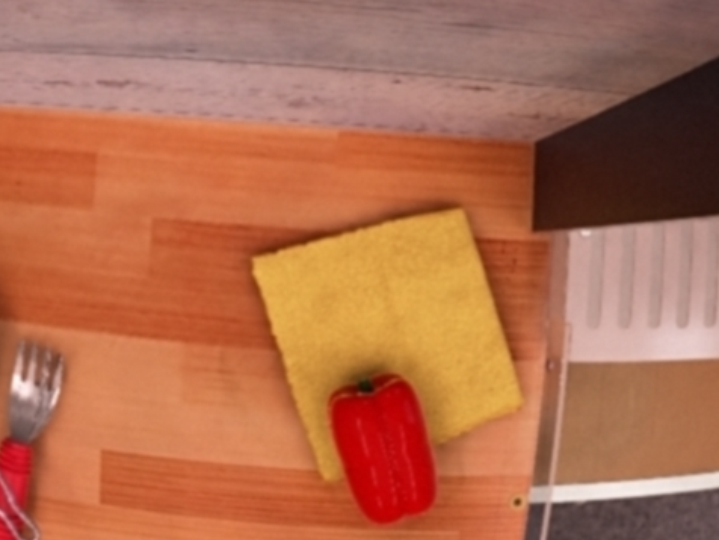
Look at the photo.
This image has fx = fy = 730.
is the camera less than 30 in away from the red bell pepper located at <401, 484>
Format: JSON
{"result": true}

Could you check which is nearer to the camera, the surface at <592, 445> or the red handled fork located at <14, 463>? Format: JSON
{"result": "red handled fork located at <14, 463>"}

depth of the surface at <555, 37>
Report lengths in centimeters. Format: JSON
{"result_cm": 19.3}

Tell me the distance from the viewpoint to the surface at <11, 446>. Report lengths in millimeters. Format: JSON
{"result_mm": 339}

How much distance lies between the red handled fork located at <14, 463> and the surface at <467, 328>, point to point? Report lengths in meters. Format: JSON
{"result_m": 0.242}

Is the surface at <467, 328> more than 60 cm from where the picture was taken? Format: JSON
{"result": false}

